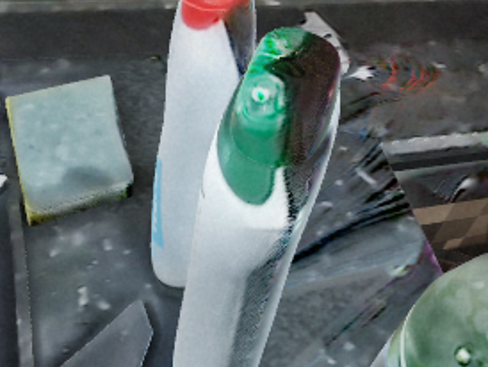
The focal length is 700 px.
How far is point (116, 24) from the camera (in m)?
0.61
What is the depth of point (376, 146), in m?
0.63
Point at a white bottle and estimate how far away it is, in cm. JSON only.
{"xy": [301, 79], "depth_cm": 25.0}
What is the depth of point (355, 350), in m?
0.49
